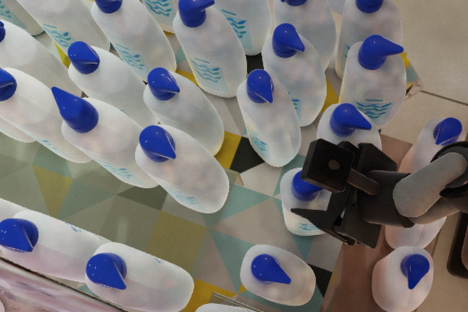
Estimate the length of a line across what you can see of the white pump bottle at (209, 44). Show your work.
True size ~ 8.7 cm
Endpoints: (185, 56), (236, 33)
Size in the image = sqrt((236 - 185)**2 + (56 - 33)**2) = 56 px
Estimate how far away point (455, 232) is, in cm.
126.3
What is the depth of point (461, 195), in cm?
49.1
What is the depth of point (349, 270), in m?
0.96
